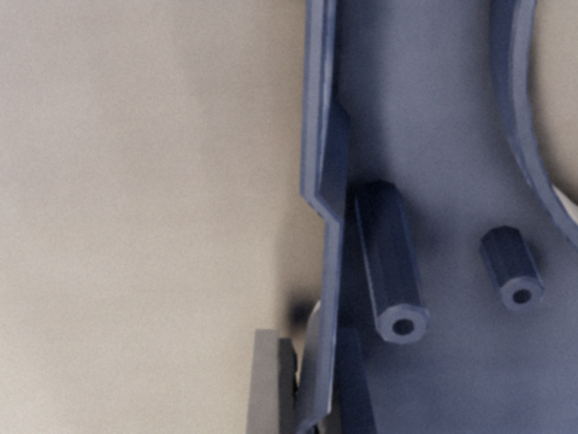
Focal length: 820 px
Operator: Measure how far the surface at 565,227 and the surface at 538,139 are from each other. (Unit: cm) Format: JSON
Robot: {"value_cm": 2.1}
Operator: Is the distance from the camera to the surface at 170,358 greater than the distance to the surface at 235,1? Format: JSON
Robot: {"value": true}
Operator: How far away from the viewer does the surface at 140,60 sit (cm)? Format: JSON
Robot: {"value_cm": 12.2}
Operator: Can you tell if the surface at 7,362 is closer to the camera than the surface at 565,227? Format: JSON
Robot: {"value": false}
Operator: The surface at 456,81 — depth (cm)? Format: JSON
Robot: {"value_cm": 12.2}
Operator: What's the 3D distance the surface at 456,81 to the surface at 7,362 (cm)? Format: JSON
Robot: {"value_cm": 9.7}
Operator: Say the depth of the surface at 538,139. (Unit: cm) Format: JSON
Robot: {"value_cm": 13.9}
